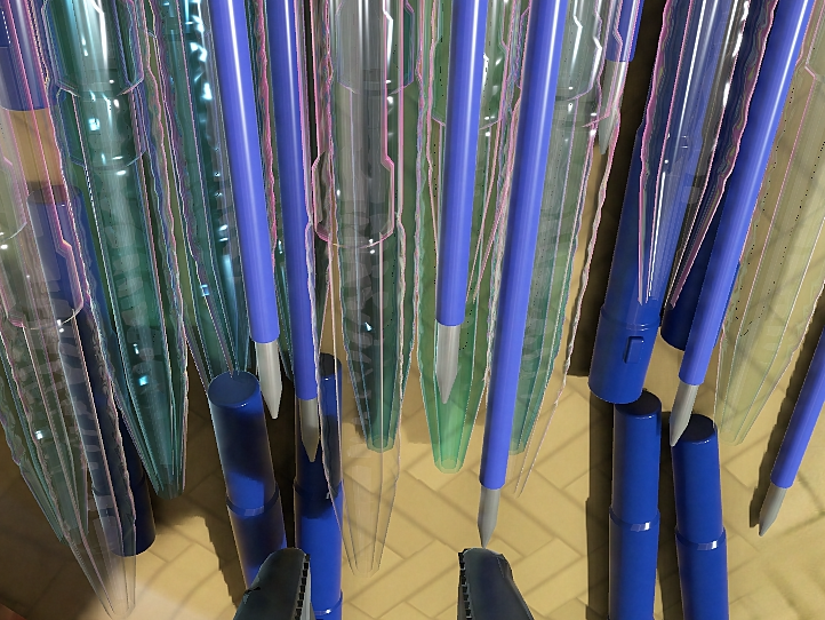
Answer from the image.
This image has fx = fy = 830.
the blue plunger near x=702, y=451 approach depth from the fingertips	2 centimetres.
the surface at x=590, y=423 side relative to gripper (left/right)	Right.
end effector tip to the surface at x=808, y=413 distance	6 centimetres.
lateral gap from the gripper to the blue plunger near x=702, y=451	4 centimetres right.
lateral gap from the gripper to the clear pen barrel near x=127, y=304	3 centimetres left.
